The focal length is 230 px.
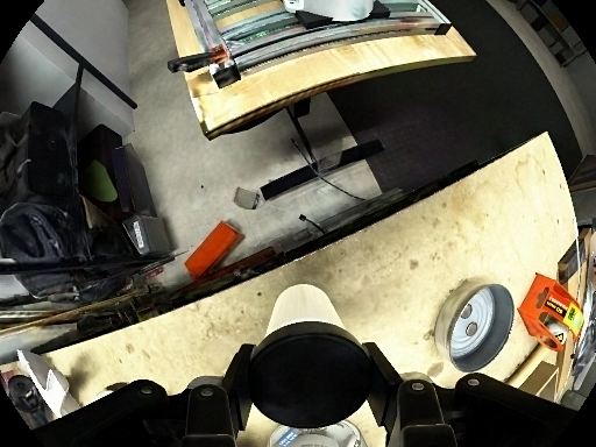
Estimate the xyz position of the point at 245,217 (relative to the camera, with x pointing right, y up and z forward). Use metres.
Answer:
(-0.259, 0.031, 1.119)

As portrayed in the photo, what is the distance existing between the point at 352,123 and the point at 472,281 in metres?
1.142

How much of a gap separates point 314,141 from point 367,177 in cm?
32.6

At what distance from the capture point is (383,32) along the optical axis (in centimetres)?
31.5

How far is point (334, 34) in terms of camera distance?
28.9 centimetres

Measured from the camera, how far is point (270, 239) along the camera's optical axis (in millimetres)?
1113

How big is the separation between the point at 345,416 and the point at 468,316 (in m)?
0.178

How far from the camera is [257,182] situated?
1.130 meters

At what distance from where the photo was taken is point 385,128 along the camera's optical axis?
1150 mm

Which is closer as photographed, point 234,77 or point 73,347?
point 73,347

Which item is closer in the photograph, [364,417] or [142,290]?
[364,417]

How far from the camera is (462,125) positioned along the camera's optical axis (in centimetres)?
116.1

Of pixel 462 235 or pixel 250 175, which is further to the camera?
pixel 250 175

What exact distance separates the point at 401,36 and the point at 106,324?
168.8 cm

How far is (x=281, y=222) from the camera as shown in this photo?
111.8cm

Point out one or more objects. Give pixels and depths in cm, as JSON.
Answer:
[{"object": "round metal tin", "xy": [491, 311], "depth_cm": 17.5}, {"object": "orange case", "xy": [203, 261], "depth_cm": 101.6}, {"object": "orange tape dispenser", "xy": [539, 304], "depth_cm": 16.6}]

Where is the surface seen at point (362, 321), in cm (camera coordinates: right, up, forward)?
(5.5, -8.3, 18.0)

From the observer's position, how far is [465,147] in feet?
3.774
